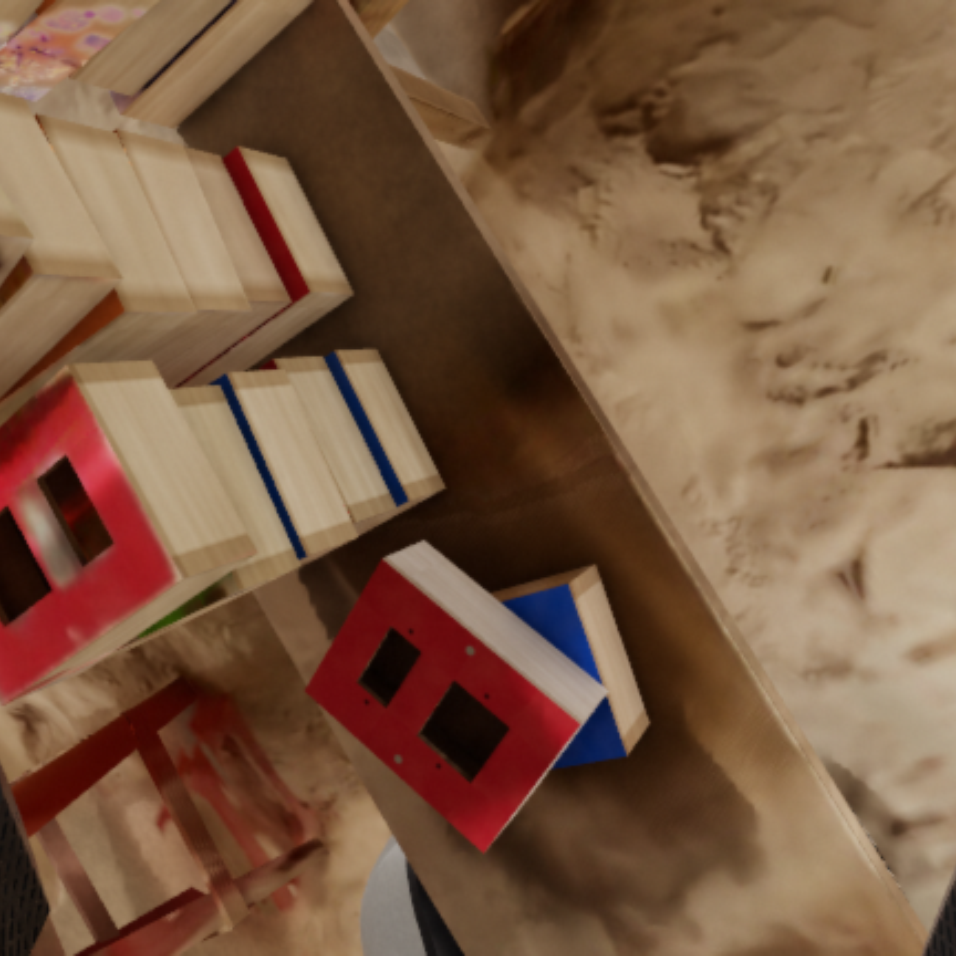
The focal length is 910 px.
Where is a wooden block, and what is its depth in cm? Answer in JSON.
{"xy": [425, 707], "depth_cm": 40.3}
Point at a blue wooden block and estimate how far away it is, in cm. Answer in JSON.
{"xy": [596, 651], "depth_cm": 41.3}
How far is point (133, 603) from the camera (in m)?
0.31
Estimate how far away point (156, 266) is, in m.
0.36
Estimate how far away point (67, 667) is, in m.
0.34
